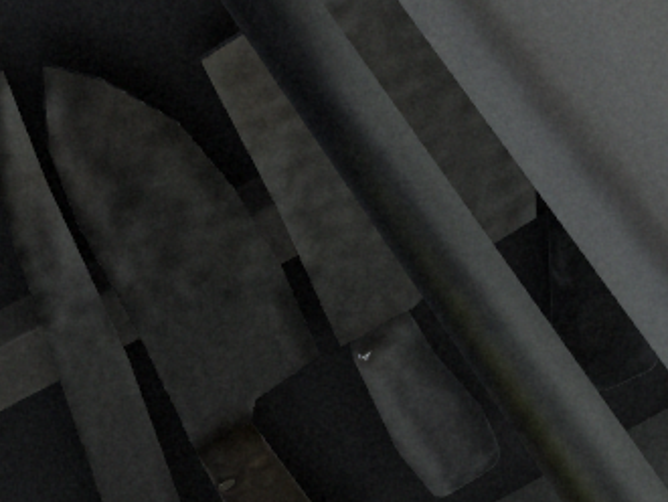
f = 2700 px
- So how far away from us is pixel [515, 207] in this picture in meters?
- 0.819 metres
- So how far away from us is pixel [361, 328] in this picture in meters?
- 0.828 metres
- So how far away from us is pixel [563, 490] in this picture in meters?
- 0.402 metres
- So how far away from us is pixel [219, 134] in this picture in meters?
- 0.738 metres
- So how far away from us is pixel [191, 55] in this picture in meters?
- 0.705 metres
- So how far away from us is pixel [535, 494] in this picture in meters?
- 1.001 metres
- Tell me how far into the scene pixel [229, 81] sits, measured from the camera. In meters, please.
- 0.696 metres
